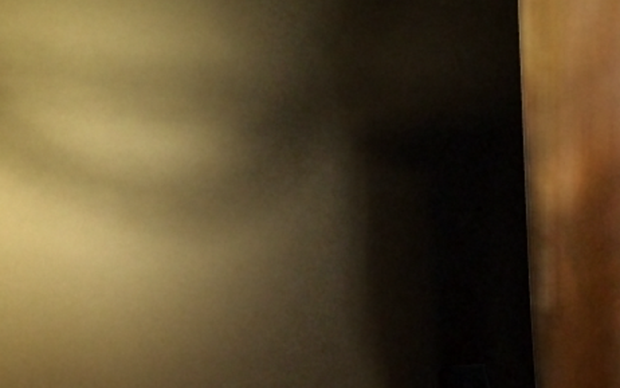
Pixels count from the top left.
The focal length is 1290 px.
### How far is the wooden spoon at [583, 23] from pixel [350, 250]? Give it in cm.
about 4.3 centimeters

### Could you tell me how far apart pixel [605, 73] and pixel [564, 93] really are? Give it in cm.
about 0.6 centimeters

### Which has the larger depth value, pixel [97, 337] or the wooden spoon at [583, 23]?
pixel [97, 337]

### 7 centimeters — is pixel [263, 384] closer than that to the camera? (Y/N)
N

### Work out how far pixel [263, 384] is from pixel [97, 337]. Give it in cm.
about 2.4 centimeters

